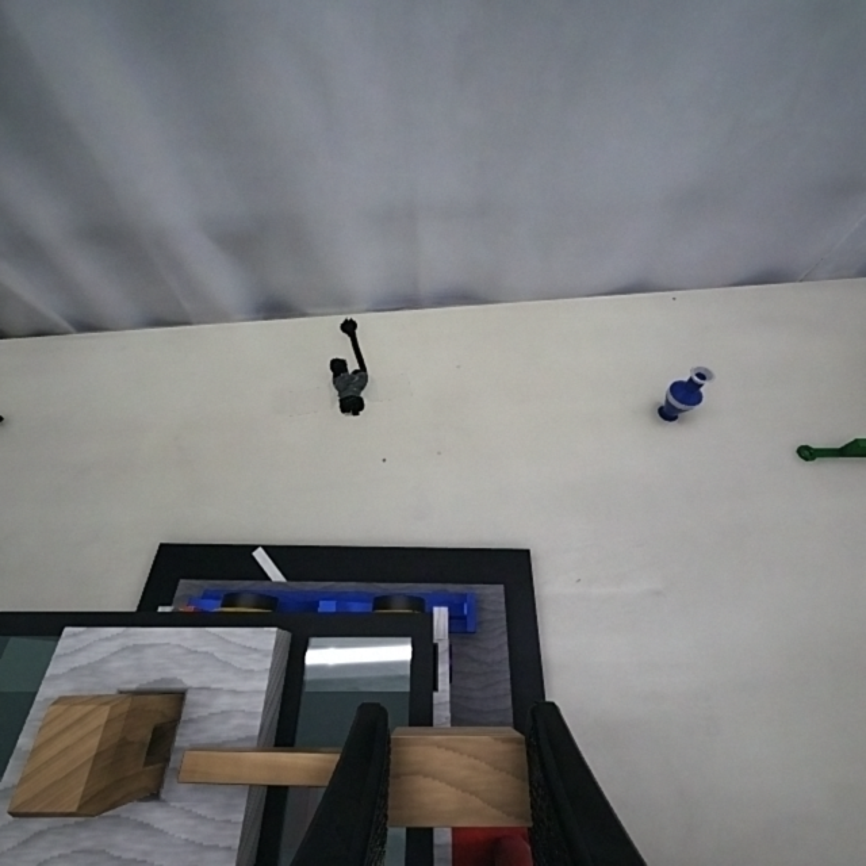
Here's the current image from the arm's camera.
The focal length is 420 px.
[request] I need to know whether the vase is less than 60 cm from the hand's fingertips. Yes or no?
[reply] Yes
